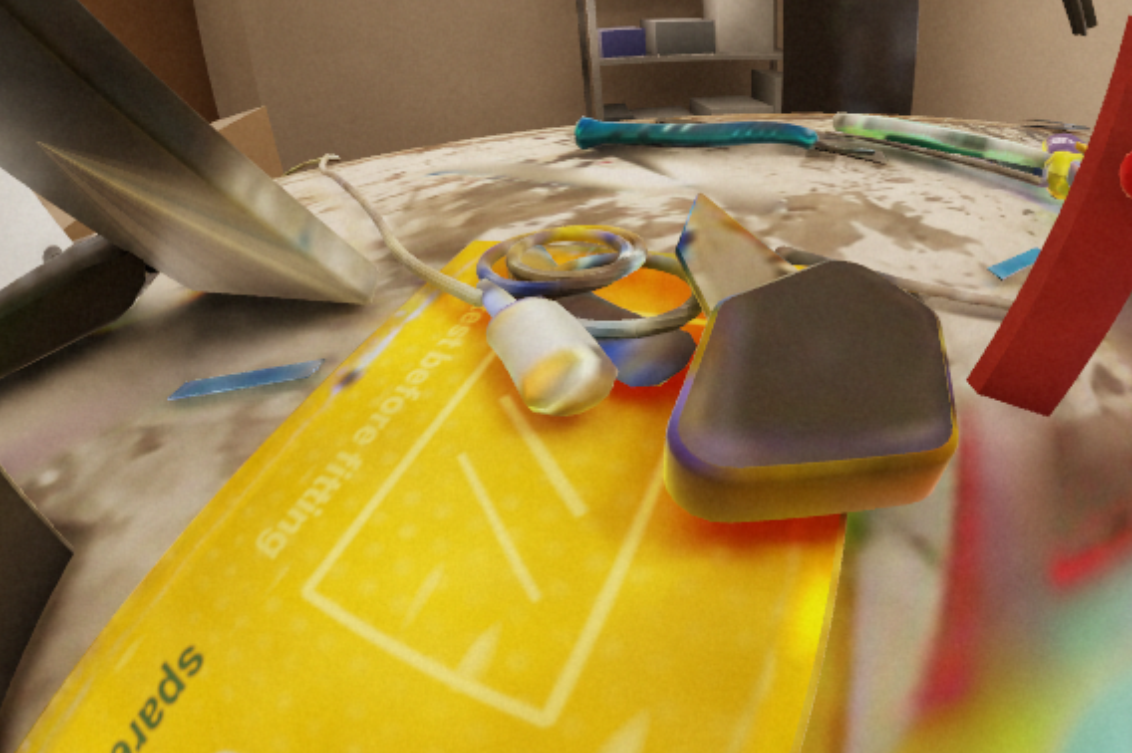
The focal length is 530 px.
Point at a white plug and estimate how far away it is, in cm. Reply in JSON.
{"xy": [565, 369], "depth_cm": 7.0}
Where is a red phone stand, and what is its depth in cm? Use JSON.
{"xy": [1117, 230], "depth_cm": 5.9}
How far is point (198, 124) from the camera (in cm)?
6.8
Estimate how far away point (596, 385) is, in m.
0.070
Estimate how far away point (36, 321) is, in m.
0.102
